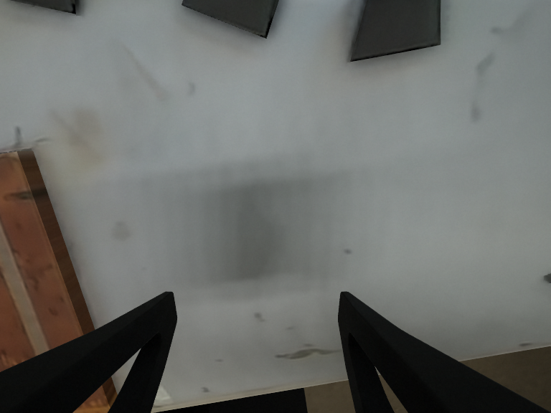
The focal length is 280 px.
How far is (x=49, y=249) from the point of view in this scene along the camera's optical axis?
15.4 centimetres

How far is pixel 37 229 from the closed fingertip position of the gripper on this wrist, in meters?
0.133

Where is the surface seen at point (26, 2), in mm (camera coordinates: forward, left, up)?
(130, 116, 95)

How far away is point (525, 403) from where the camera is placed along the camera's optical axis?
0.147ft

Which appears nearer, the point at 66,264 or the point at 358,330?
the point at 358,330

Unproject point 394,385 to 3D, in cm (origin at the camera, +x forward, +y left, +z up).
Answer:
(6.1, -2.6, -3.9)

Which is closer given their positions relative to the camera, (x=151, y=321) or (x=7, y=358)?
(x=151, y=321)

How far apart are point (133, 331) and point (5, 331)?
15.6 centimetres

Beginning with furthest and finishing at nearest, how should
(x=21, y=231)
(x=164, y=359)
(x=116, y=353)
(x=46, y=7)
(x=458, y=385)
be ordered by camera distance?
(x=21, y=231) → (x=46, y=7) → (x=164, y=359) → (x=116, y=353) → (x=458, y=385)

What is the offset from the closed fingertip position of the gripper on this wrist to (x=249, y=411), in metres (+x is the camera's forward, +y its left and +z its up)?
(0.689, 0.068, -0.550)

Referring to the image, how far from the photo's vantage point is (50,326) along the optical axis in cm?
16.5

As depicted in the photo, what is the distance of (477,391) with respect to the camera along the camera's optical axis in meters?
0.047

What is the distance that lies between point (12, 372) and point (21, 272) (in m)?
0.140

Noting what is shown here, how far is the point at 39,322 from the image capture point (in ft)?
0.539

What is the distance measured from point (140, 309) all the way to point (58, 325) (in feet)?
0.411

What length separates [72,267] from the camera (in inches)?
6.54

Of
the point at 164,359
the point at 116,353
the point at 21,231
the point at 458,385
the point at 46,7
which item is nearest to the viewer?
the point at 458,385

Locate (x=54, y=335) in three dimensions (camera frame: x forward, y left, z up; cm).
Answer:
(16.7, 13.3, -7.7)

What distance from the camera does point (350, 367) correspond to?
91 millimetres

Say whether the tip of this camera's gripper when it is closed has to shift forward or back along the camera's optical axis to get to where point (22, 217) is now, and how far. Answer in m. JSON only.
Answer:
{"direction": "forward", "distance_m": 0.042}

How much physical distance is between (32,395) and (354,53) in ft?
0.536

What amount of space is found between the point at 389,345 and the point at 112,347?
0.216 feet

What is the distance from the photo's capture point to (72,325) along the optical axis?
16.5 centimetres

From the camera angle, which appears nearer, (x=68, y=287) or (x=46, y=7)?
(x=46, y=7)

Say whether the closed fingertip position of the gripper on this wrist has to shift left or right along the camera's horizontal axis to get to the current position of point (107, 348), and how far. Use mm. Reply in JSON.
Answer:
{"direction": "left", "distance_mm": 33}

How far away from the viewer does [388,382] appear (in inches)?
2.51
